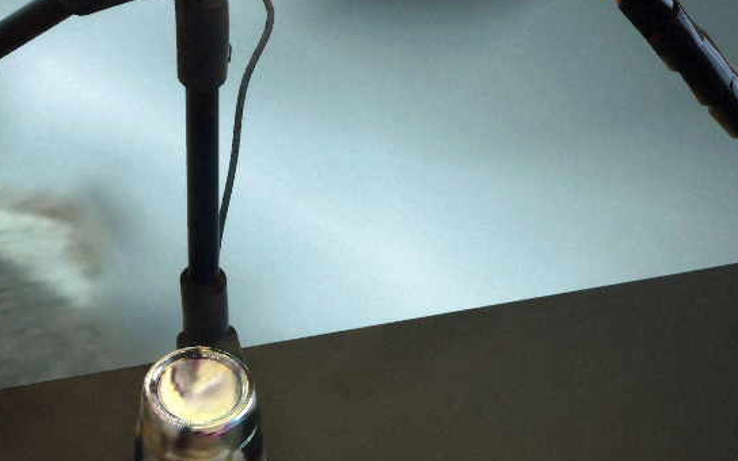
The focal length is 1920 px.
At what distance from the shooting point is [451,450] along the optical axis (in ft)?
2.979

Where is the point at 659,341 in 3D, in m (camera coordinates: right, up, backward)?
(0.146, -0.056, -0.966)

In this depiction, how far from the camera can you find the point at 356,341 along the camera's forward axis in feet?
3.131

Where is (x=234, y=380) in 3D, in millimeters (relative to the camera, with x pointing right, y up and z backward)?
(-59, -66, -841)

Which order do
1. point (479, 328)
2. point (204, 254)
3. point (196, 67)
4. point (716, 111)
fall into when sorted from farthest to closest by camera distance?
point (479, 328), point (204, 254), point (196, 67), point (716, 111)

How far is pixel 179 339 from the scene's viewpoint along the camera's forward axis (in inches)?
36.97

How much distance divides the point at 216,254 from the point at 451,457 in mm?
147

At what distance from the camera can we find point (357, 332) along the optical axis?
0.958 meters

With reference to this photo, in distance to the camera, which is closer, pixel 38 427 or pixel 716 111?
pixel 716 111

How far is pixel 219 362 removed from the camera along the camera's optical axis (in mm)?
848

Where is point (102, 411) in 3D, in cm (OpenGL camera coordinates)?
(-12.7, -8.6, -91.3)

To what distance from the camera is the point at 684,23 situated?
358 mm

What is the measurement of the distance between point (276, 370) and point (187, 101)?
0.164 metres

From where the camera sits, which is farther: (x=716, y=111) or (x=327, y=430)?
(x=327, y=430)

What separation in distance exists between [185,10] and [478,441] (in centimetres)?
25.8

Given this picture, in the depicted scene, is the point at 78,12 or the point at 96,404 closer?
the point at 78,12

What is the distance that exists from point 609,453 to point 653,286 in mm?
116

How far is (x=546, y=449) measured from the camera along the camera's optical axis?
0.912m

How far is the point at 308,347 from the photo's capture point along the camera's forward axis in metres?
0.949

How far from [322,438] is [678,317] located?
20.0 cm

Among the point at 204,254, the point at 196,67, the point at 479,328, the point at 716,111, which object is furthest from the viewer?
the point at 479,328

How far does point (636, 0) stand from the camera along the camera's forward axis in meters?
0.351

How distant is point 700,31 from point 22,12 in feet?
1.767
